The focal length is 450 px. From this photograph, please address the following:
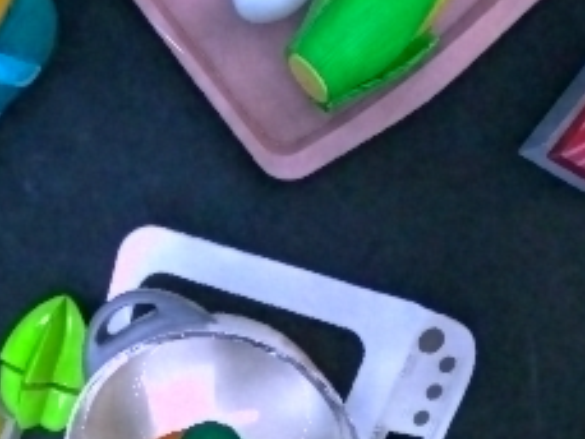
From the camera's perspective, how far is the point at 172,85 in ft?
0.796

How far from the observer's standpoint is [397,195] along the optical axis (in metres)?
0.254

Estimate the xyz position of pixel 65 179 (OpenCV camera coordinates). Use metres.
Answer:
(-0.131, -0.023, 0.237)

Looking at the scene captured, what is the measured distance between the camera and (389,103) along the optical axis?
0.239 meters

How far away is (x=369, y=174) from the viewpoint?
0.253 m

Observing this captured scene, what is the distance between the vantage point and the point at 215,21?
0.242m

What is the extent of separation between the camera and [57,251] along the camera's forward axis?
0.236m

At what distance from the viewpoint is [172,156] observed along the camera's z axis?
9.56 inches

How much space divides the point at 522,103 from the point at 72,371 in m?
0.256

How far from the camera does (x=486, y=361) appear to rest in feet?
0.852

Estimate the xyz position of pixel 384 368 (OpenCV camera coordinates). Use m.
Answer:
(0.039, 0.072, 0.220)

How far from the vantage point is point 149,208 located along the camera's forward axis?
242 millimetres

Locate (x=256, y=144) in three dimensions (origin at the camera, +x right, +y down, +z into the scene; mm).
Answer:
(-23, -34, 233)
